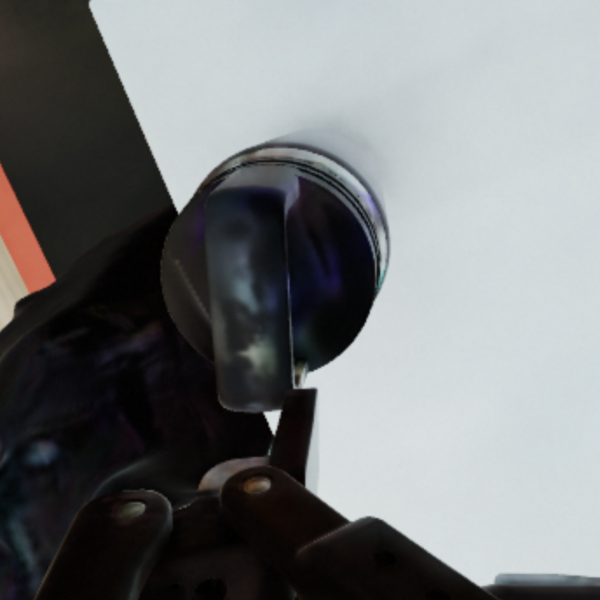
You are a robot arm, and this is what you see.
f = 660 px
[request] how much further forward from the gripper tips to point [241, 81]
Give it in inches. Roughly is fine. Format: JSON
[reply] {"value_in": 12}
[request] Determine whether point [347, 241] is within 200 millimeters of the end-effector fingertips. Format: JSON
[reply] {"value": true}
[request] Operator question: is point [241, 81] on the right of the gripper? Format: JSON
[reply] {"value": false}
